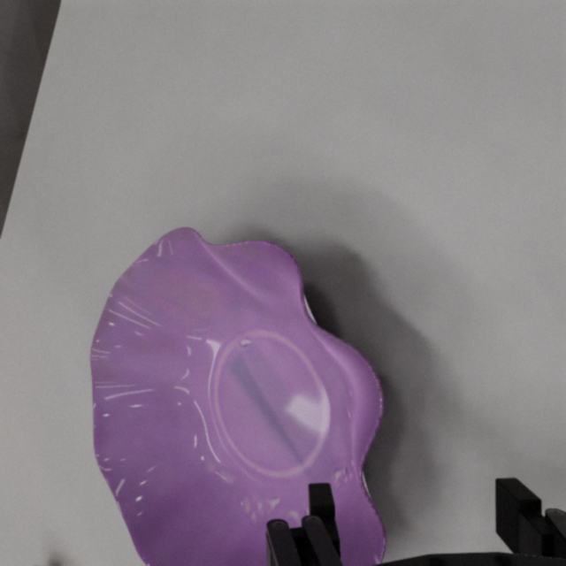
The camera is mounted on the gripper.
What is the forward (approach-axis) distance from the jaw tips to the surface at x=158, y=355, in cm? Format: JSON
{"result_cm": 18.2}

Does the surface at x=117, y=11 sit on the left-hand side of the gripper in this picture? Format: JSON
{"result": true}

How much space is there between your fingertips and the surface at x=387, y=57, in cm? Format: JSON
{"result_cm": 21.6}

